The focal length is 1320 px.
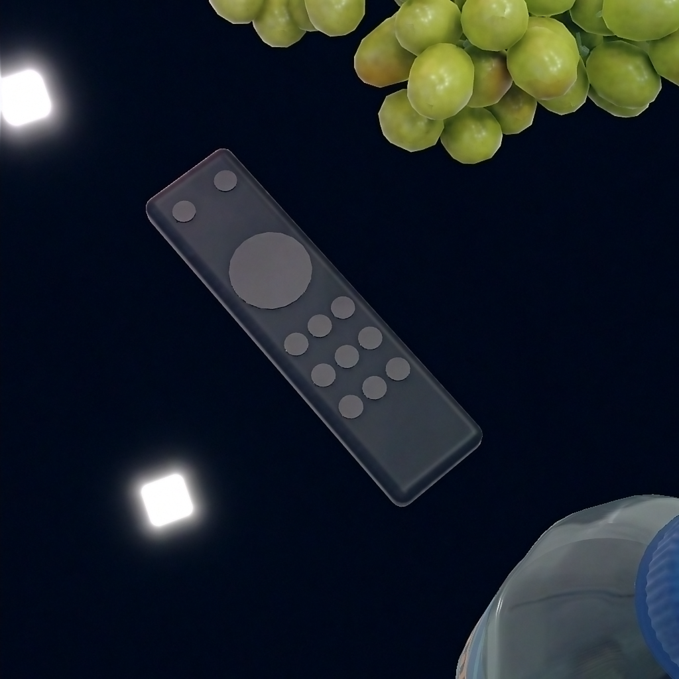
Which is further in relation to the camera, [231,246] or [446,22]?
[231,246]

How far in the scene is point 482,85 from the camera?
42.0 centimetres

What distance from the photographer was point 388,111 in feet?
1.466

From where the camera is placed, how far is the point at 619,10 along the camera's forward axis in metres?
0.414

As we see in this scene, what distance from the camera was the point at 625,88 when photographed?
43.0 cm

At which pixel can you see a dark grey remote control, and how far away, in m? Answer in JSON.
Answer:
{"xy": [374, 419], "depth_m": 0.426}

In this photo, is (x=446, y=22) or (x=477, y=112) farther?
(x=477, y=112)

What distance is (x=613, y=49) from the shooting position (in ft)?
1.427

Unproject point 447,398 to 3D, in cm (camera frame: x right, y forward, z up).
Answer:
(3.5, 42.8, -1.9)

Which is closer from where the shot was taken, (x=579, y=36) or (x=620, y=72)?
(x=620, y=72)

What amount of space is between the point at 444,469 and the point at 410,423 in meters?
0.018

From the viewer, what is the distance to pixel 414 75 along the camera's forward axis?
1.320 ft

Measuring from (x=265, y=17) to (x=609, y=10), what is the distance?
0.121m

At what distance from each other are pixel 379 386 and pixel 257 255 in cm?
6.2

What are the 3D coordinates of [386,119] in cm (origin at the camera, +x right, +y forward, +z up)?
(1.6, 44.7, 7.5)

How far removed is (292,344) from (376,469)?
0.050 metres

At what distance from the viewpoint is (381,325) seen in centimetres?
43.7

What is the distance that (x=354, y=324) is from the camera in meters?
0.437
